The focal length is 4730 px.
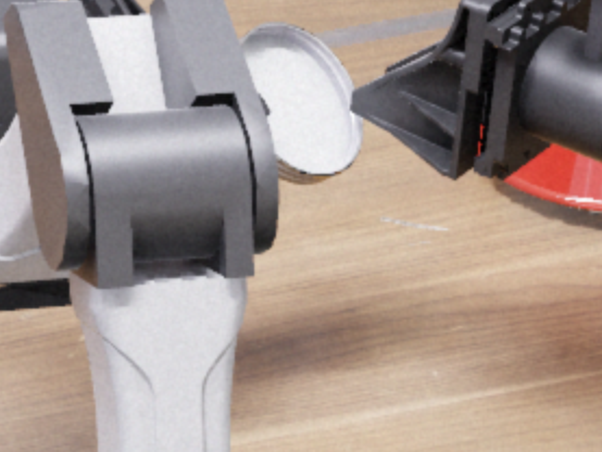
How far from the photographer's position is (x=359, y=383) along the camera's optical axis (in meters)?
2.479

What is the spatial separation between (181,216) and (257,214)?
0.032m

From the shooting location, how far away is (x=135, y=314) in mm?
1919

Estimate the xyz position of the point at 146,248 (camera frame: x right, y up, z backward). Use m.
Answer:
(-0.063, -0.009, -1.922)

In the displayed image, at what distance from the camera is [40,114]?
1.931 meters

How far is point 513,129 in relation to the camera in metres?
2.340

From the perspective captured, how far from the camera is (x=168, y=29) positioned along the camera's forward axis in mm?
1975

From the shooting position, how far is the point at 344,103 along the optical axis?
2431 mm

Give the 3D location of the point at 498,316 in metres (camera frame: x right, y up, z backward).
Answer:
(0.106, -0.049, -2.546)

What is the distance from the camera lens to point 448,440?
2.441 m

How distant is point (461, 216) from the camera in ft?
8.633

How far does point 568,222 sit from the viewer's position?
8.646ft

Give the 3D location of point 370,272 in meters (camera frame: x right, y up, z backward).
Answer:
(0.038, -0.025, -2.573)
